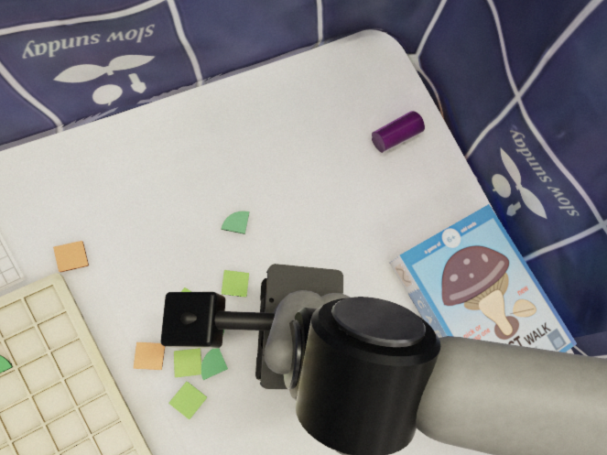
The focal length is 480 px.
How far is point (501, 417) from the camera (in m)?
0.217
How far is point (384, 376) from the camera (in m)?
0.205
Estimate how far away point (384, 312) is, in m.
0.236
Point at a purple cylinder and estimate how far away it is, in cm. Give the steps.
Position in the image: (411, 126)
Opposite edges: (374, 144), (422, 118)
Span in pixels = √((422 - 374)² + (144 - 118)²) = 55 px
Real span ≈ 6.3 cm
Distance = focal length × real span / span in pixels = 480 × 6.3 / 55 = 55.0 cm
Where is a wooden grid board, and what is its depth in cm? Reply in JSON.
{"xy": [71, 452], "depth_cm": 43.6}
